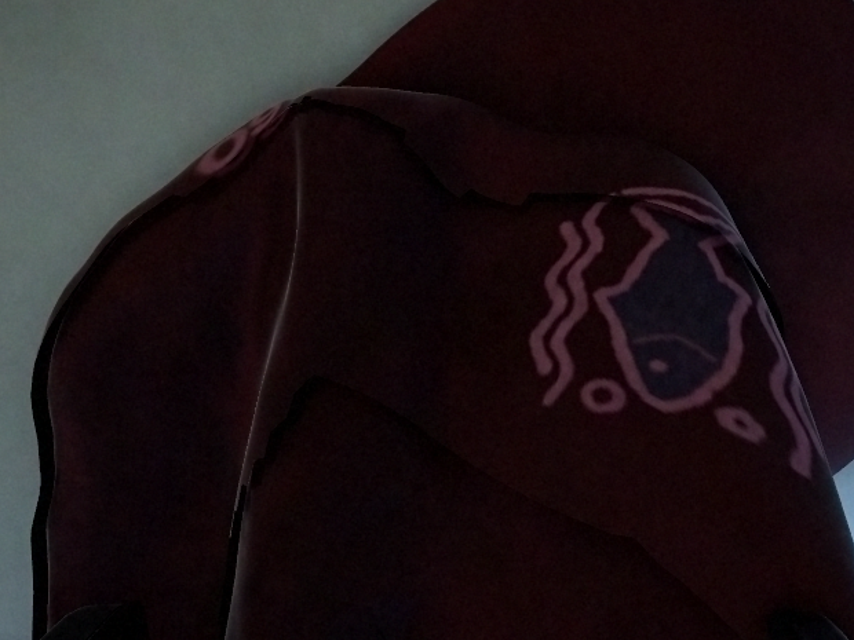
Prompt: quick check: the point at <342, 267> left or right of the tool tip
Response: Left!

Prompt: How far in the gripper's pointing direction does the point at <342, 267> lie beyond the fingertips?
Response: Close to 1.8 centimeters.

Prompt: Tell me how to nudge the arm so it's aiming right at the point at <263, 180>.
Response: Just 4.8 centimeters to the left and 7.3 centimeters up.

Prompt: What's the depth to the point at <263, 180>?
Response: 9.4 centimeters, roughly.

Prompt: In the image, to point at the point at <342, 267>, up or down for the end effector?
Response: Should be up.

